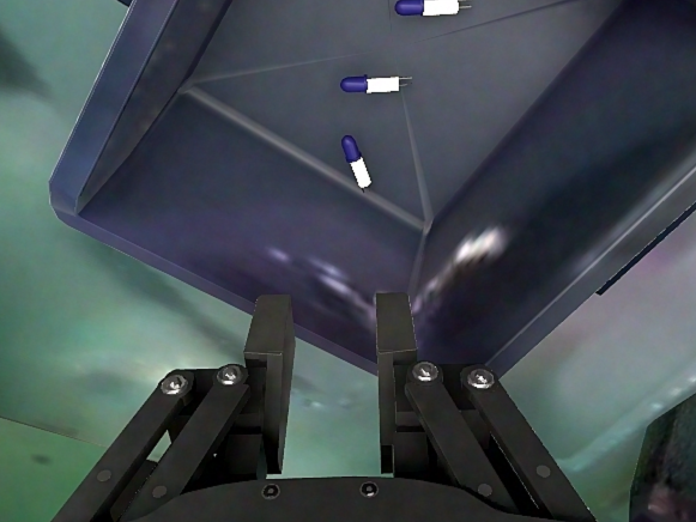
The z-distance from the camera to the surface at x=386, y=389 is 132 mm.
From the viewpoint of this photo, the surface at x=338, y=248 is 229 mm away.
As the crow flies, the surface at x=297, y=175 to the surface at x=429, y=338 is 70 mm.
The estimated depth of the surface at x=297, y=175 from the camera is 229 mm.
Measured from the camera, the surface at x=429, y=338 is 218 mm away.
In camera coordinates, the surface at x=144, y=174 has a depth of 204 mm.
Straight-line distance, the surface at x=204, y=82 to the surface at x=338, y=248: 69 mm.
